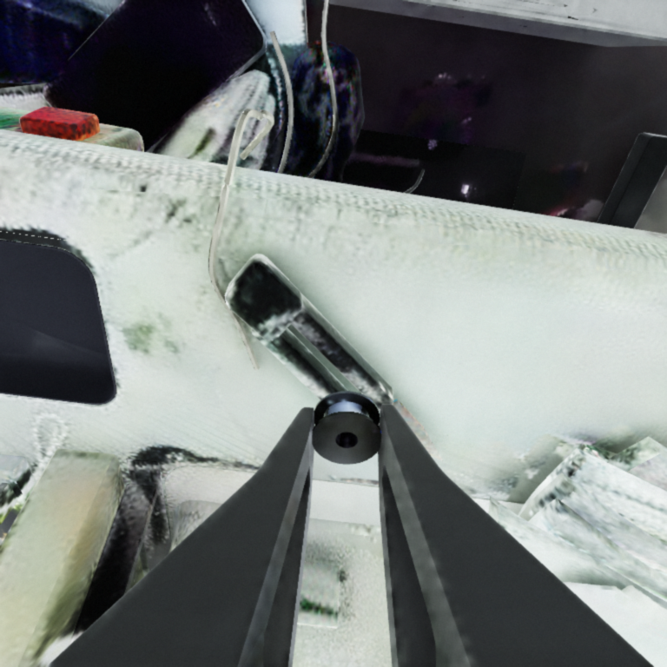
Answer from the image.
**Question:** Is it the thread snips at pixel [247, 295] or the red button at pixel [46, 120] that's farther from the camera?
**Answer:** the red button

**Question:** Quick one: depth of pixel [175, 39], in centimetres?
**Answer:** 30.1 cm

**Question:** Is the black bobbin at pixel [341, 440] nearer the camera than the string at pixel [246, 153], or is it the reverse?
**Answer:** the black bobbin

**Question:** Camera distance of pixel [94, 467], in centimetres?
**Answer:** 18.1 cm

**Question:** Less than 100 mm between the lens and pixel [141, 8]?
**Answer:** no

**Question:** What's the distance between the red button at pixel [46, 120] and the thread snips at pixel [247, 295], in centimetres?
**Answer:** 11.1 cm

